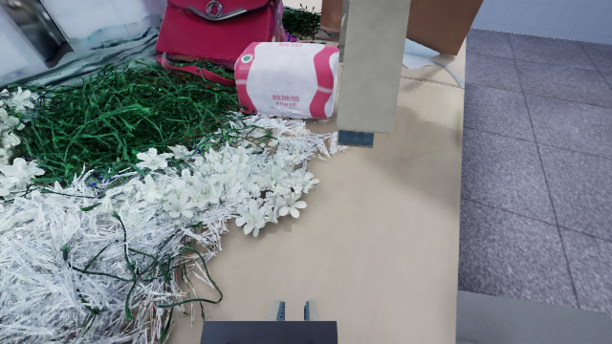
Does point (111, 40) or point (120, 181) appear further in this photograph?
point (111, 40)

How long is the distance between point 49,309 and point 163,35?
47.1 centimetres

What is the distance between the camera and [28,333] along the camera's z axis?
0.170 metres

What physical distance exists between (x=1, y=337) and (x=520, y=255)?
4.570 ft

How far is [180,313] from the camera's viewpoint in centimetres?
21.1

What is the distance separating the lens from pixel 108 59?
446mm

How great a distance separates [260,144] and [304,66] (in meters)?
0.120

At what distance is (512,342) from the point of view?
58.0 centimetres

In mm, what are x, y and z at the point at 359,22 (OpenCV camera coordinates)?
(19, -53, 89)

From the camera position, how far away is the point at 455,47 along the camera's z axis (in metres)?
0.512

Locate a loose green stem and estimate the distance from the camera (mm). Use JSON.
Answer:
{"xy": [185, 248], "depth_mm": 242}

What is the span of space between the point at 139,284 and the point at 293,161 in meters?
0.194

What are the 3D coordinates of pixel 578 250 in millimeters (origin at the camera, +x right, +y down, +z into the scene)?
(1116, 324, 1036)

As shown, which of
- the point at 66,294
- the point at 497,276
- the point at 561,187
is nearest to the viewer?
the point at 66,294

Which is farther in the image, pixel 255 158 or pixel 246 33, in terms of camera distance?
pixel 246 33

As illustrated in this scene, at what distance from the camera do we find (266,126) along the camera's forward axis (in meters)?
0.380

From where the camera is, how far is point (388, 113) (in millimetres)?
90

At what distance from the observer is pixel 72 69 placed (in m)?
0.410
